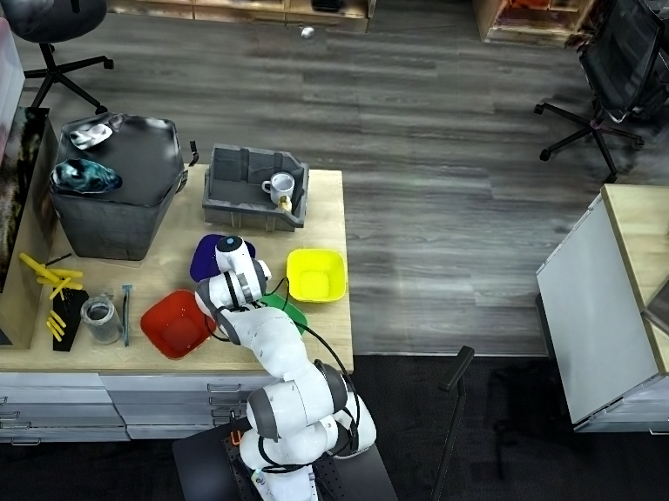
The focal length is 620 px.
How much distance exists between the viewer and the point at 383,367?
2.965 m

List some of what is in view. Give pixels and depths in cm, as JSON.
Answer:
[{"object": "teal cloth", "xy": [71, 170], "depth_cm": 183.2}, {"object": "drawer", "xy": [224, 383], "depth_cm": 204.5}, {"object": "gray plastic bin", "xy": [223, 177], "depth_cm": 229.5}, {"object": "yellow bowl", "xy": [318, 270], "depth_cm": 216.7}]

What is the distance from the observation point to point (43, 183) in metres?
1.976

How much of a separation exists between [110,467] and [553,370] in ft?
6.828

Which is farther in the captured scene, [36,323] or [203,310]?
[36,323]

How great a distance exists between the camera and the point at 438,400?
9.566ft

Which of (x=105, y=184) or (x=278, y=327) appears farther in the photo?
(x=105, y=184)

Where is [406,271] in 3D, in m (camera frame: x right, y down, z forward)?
(0.376, 0.112, 3.254)

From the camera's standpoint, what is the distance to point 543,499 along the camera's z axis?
274.4 cm

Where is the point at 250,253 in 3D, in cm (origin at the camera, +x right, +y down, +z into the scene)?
(-28.6, 1.0, 211.8)

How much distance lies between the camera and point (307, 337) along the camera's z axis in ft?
6.709

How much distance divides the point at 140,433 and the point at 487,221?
2121 millimetres

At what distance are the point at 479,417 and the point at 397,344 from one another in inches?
19.97

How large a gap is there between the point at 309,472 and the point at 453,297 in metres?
1.552

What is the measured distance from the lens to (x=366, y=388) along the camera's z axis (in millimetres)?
2900

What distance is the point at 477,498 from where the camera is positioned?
2.709 m

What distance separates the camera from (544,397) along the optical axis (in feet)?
9.816

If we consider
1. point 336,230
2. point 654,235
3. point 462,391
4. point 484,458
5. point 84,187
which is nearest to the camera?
point 462,391
